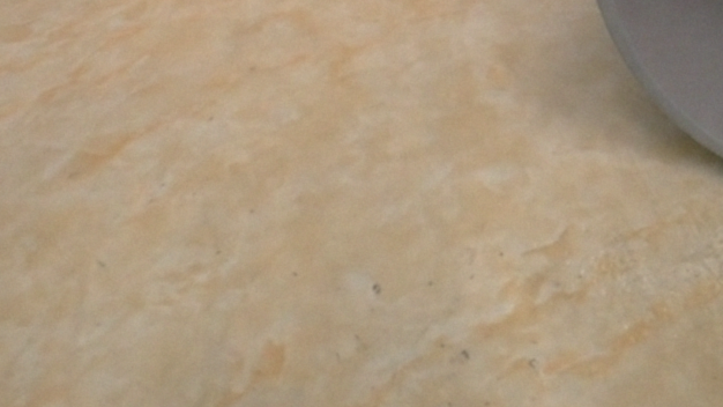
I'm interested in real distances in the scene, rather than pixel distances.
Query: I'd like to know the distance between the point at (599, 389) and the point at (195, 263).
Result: approx 21.4 cm
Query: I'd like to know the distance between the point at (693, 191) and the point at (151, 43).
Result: approx 38.9 cm
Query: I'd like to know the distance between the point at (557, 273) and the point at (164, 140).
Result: approx 26.2 cm
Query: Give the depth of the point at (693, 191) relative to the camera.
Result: Around 27.5 cm.
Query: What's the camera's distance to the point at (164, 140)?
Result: Its depth is about 41.9 cm.
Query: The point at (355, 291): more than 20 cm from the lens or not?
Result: yes
